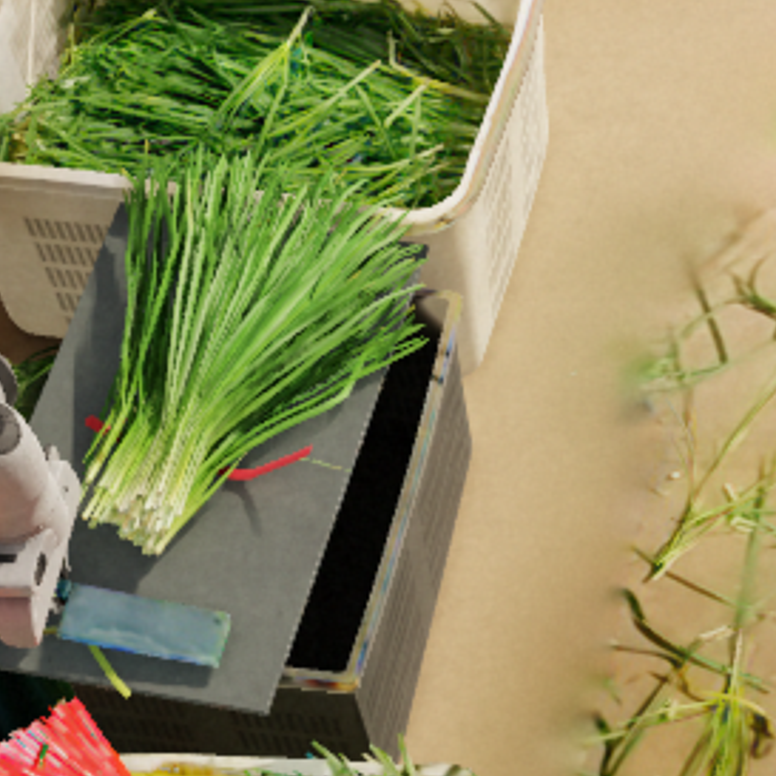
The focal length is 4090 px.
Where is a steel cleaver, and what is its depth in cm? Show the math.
Pixel: (95, 618)
Edge pixels: (65, 609), (226, 642)
Apparent size = √((226 − 65)² + (642 − 609)²) = 164 px
Actual size ≈ 17.6 cm
Distance = focal length × actual size ÷ apparent size = 4090 × 17.6 ÷ 164 = 438.9 cm
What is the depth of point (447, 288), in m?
4.605
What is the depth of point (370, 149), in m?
4.754
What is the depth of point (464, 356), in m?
4.721
